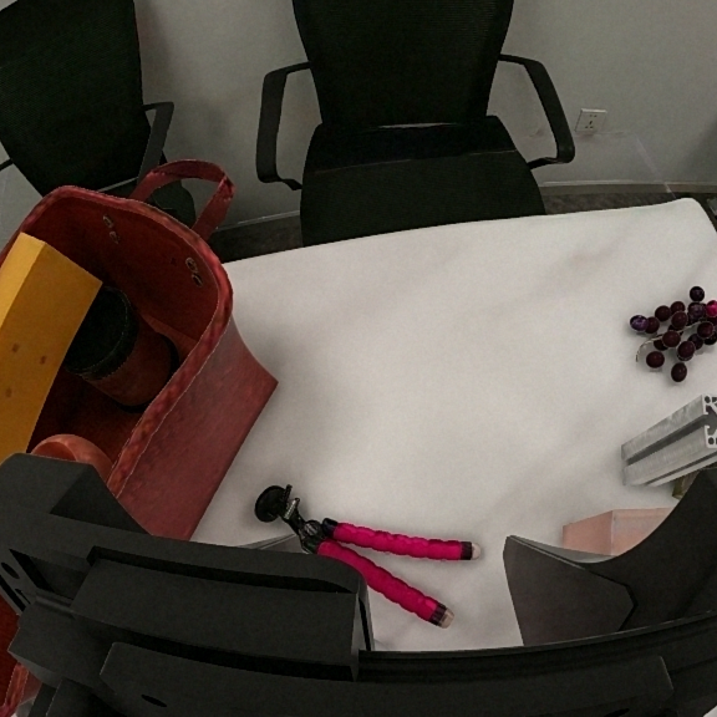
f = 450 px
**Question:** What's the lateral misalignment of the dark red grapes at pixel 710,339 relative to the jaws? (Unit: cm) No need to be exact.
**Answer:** 32 centimeters to the right

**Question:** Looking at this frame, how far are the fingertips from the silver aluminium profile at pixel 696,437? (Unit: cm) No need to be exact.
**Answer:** ~22 centimeters

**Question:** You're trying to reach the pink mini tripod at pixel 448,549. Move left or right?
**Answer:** right

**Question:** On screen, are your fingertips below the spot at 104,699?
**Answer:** no

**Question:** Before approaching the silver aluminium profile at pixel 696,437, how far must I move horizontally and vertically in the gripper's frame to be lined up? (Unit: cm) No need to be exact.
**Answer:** 20 centimeters to the right / 4 centimeters down

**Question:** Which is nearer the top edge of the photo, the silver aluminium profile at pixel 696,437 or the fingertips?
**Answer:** the silver aluminium profile at pixel 696,437

